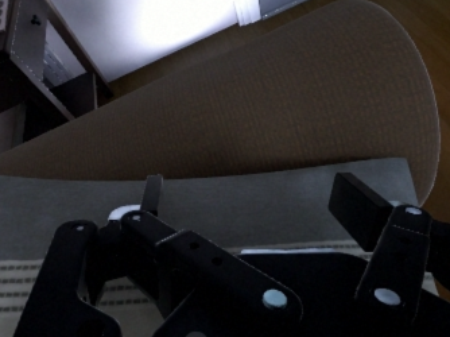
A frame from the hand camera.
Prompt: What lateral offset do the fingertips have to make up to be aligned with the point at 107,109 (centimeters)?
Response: Left: 10.7 centimeters

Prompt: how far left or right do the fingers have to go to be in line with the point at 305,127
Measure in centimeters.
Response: Right: 5.8 centimeters

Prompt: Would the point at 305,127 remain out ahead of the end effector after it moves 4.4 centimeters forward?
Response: Yes

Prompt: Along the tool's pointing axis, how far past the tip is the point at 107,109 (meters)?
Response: Approximately 0.161 meters

